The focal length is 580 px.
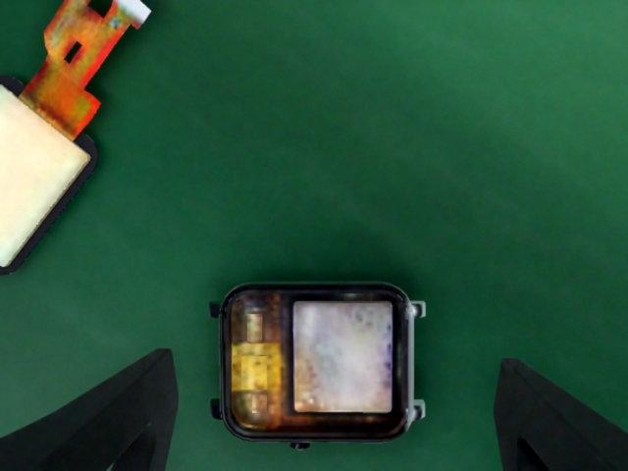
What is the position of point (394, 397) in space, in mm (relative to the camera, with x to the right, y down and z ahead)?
(20, 39, 139)

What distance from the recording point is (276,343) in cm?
13.9

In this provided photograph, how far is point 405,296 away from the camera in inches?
5.25

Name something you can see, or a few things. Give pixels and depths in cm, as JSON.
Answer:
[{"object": "black housing", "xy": [274, 343], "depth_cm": 13.9}]

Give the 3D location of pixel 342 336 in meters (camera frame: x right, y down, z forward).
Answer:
(0.007, 0.024, 0.137)

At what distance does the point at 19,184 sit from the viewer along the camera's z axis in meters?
0.142

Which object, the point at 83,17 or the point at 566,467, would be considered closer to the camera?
the point at 566,467

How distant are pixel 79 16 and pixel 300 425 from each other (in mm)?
112

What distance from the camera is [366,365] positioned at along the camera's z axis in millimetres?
137

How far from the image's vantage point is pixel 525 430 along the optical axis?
96 millimetres

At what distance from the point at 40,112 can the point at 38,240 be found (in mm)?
32

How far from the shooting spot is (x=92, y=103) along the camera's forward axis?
140 mm

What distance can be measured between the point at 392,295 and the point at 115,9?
9.4cm

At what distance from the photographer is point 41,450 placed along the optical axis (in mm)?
70

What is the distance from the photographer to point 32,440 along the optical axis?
0.073 metres

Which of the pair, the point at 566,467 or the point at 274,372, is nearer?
the point at 566,467

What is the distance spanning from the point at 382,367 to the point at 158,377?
5.5 cm

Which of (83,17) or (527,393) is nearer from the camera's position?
(527,393)
